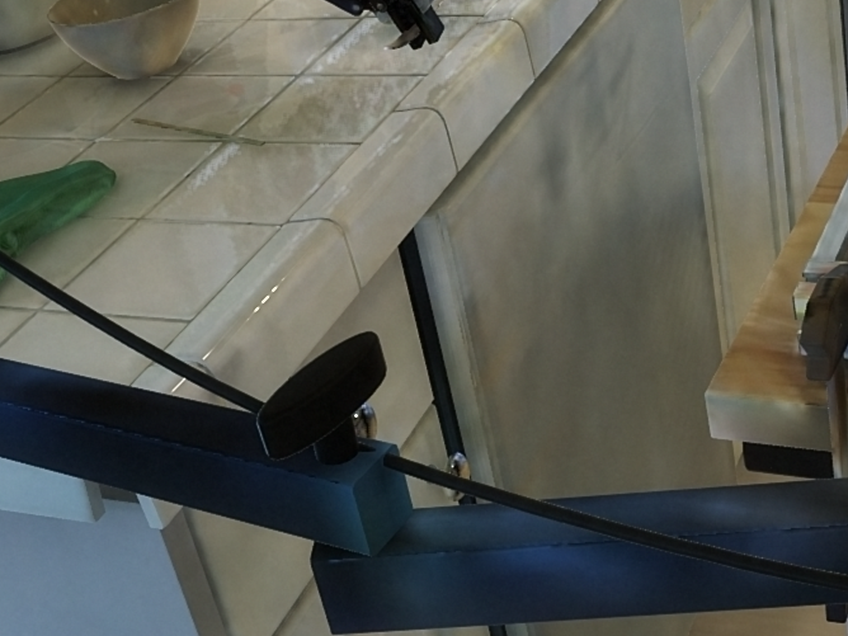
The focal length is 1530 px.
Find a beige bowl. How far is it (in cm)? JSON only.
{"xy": [121, 43], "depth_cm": 119.4}
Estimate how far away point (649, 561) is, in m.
0.392
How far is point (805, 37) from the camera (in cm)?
216.2
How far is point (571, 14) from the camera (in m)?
1.287
